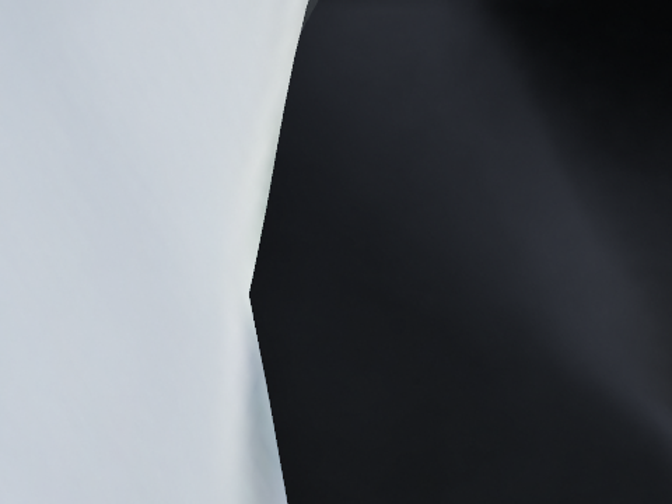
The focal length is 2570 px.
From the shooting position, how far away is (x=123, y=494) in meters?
0.34

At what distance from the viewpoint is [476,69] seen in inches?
17.68

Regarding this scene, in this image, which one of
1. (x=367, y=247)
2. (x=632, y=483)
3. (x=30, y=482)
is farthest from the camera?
(x=367, y=247)

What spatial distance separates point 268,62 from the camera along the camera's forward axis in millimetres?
363

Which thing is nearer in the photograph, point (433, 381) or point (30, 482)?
point (30, 482)

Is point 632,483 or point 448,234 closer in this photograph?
point 632,483

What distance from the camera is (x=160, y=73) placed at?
0.35 metres

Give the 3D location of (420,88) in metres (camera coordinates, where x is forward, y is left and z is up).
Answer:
(0.446, -0.015, 0.028)

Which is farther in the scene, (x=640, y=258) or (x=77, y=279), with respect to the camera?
(x=640, y=258)

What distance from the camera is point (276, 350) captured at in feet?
1.39

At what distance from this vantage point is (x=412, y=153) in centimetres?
43.9

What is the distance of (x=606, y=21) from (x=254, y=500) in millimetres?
141

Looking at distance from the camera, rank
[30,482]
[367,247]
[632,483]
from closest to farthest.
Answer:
1. [30,482]
2. [632,483]
3. [367,247]

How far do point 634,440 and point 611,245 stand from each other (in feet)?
0.13

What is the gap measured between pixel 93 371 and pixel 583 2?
14.8cm

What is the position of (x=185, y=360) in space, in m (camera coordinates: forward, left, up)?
(0.347, 0.020, -0.015)

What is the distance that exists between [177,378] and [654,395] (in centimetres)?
9.6

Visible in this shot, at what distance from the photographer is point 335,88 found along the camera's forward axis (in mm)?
446

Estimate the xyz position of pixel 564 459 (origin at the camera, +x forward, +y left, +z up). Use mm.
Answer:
(405, -36, -33)

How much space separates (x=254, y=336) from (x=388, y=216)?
0.280ft

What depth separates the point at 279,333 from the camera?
0.42m

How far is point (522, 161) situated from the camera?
437 mm
